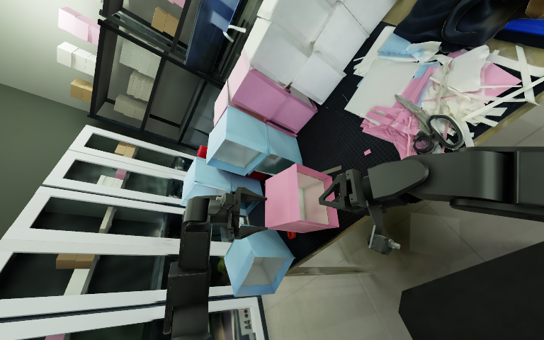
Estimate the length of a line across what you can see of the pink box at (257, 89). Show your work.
Physical size: about 21.5 cm
Endpoints: (232, 70), (279, 106)
Size in pixels = sqrt((279 - 232)^2 + (106 - 70)^2) = 59 px
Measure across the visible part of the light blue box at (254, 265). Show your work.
Physical size: about 22.9 cm
Endpoints: (228, 273), (293, 255)
Size in pixels = sqrt((293 - 228)^2 + (273 - 255)^2) = 67 px
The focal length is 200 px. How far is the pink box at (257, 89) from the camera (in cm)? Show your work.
Depth = focal length * physical size / size in pixels = 200 * 21.5 / 59 = 72.9 cm
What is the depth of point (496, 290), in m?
0.65
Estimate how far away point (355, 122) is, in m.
0.61
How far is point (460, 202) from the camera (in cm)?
24.5
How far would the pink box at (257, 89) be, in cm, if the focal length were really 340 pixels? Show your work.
Depth = focal length * physical size / size in pixels = 340 * 21.5 / 59 = 123.9 cm
